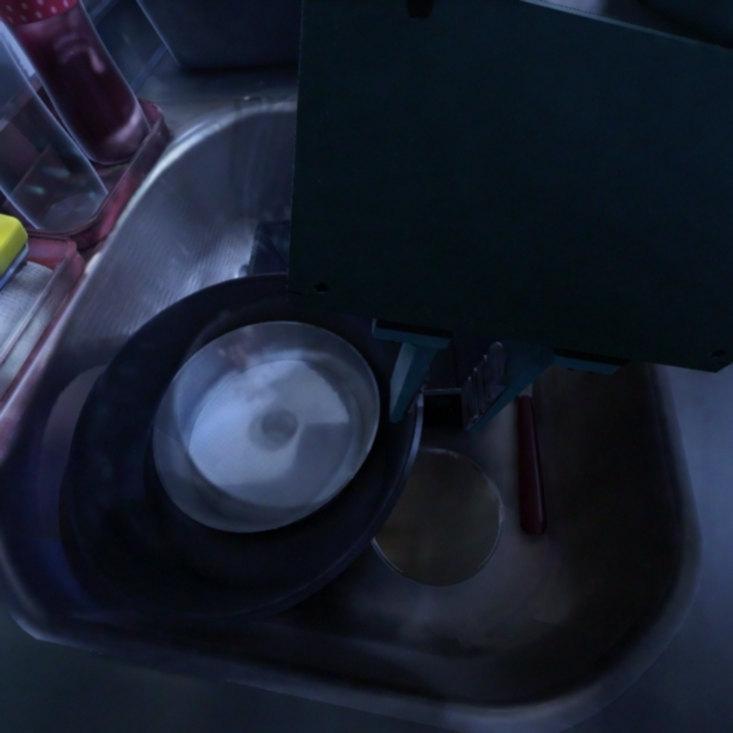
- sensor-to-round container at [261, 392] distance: 32.6 cm
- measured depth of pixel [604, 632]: 18.8 cm
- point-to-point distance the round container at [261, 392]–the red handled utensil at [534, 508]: 19.9 cm
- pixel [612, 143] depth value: 9.5 cm
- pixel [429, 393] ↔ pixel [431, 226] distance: 20.9 cm
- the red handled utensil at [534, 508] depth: 31.2 cm
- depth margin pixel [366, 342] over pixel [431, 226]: 18.0 cm
